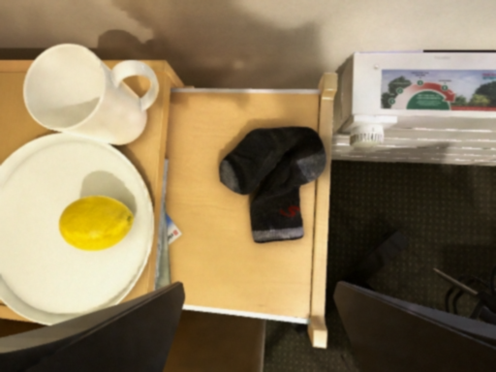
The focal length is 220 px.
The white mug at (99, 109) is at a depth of 0.228 metres.
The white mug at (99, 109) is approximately 0.084 metres in width.
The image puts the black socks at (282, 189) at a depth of 0.300 metres.
